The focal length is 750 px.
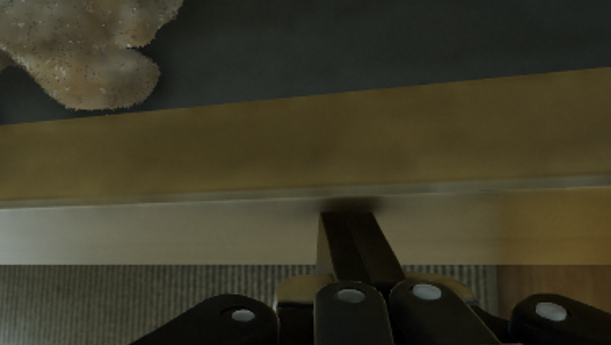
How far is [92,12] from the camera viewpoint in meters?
0.34

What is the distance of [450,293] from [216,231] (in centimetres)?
9.8

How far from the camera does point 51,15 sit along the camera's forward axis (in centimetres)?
33.7

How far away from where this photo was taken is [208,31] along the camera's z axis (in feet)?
1.24

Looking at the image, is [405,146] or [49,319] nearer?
[405,146]

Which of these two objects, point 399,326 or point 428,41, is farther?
point 428,41

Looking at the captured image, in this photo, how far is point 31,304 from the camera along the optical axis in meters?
0.74

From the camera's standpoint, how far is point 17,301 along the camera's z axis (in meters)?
0.75

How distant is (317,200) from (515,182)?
3.7cm

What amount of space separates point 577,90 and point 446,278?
4.1 cm

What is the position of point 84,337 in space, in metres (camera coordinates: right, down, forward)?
(-0.213, 0.159, 0.714)

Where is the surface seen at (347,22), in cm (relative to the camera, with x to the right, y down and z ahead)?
(1.9, -7.0, 35.2)

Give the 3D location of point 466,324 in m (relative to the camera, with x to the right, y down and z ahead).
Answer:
(0.024, 0.023, 0.117)

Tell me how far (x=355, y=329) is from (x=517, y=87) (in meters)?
0.06

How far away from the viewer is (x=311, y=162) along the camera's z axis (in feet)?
0.49

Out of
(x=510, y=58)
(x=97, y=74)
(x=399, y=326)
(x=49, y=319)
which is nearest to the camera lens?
(x=399, y=326)

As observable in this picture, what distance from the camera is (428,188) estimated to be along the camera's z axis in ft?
0.46

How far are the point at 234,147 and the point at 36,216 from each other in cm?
6.1

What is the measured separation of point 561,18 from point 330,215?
0.20 meters

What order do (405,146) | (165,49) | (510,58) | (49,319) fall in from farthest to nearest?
(49,319), (165,49), (510,58), (405,146)

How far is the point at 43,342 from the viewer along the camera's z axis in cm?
72.9

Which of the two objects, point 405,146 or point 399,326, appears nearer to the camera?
point 399,326

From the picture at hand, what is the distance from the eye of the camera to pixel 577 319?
122mm
